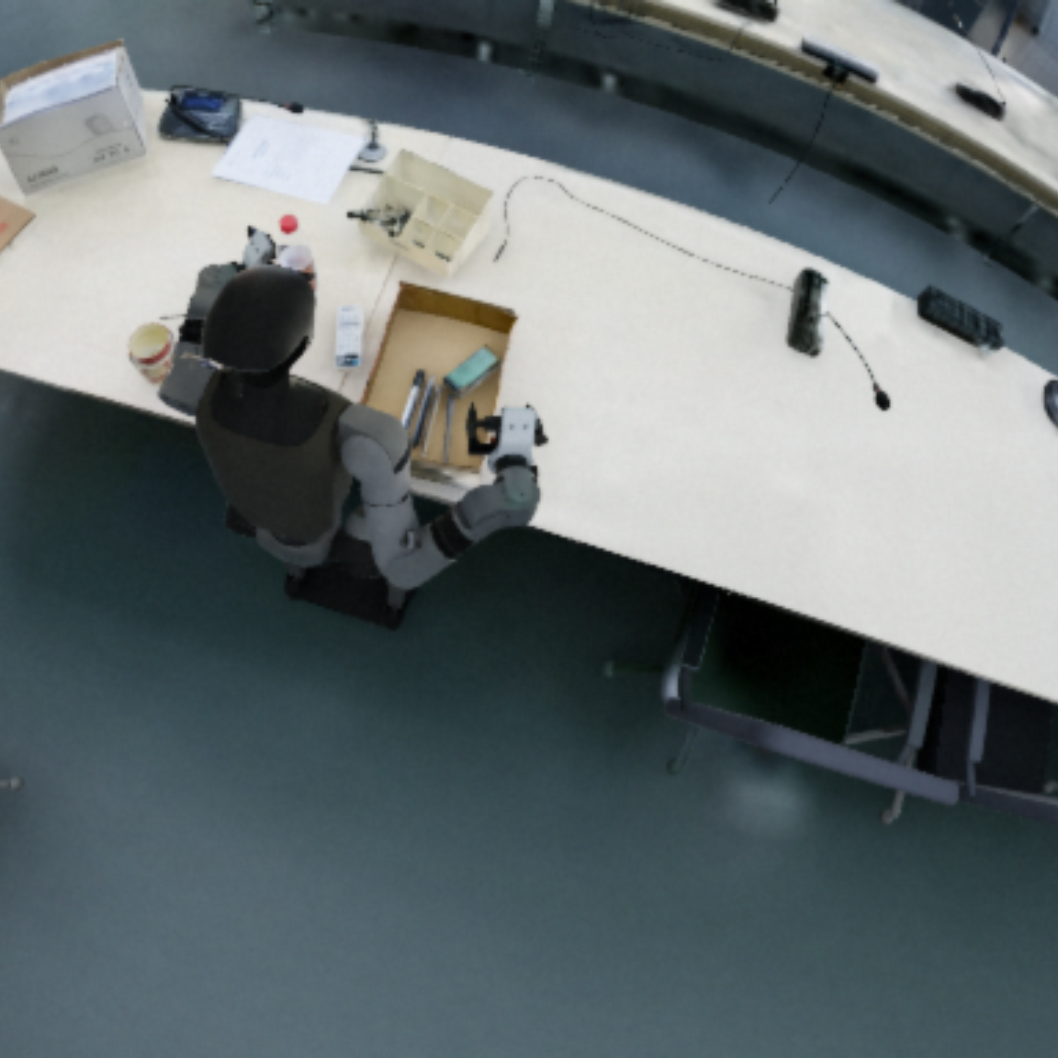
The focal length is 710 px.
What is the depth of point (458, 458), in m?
1.23
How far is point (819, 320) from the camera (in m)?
1.31
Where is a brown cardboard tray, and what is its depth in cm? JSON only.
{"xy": [409, 343], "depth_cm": 128.8}
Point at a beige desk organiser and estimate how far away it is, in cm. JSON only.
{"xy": [450, 219], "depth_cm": 131.2}
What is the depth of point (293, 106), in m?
1.36
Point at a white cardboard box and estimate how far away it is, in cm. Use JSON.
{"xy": [108, 128], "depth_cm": 129.8}
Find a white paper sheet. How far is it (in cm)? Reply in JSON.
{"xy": [301, 150], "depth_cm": 141.0}
